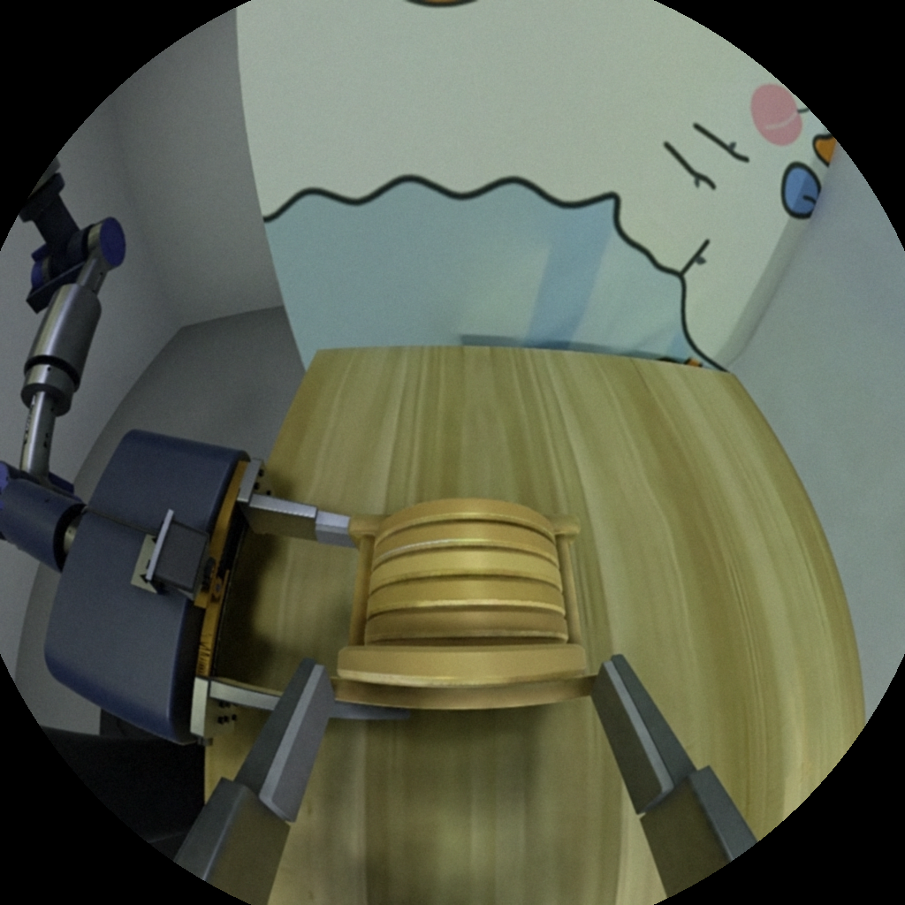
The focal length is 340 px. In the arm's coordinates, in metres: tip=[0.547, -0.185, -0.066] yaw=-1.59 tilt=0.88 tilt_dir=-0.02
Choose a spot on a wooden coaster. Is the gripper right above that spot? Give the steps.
Wooden coaster: at (454, 507)
Where the gripper would land: (463, 690)
Offset right in the image ≈ -0.003 m
Offset up in the image ≈ 0.058 m
Image right, in the arm's axes = (cos(yaw), sin(yaw)) = (cos(-1.59), sin(-1.59)) = (-0.019, -1.000)
Image up, in the arm's axes = (-sin(yaw), cos(yaw)) = (1.000, -0.019)
Move = offset right · image right + offset up · image up = -0.003 · (-0.019, -1.000) + 0.058 · (1.000, -0.019) = (0.058, 0.002) m
New position = tip + move = (0.547, -0.185) + (0.058, 0.002) = (0.605, -0.183) m
Length of the move = √(0.058² + 0.002²) = 0.058 m
Lined up (within 0.02 m)? 0.058 ≥ 0.02, so no
